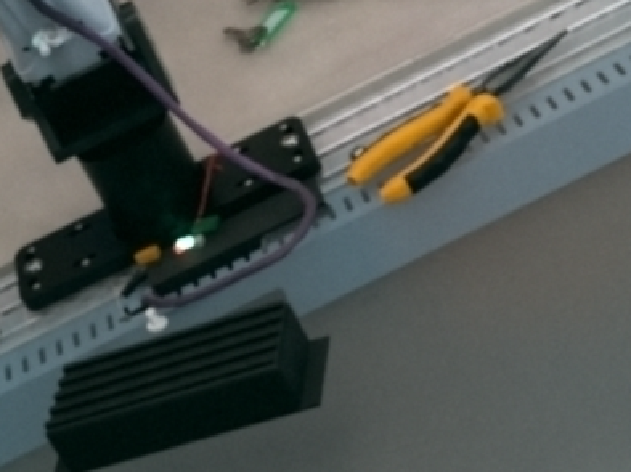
viewer distance to the black rectangular block seen at <172, 371>: 39.1 inches
longest side of the black rectangular block seen at <172, 371>: 6.1 inches
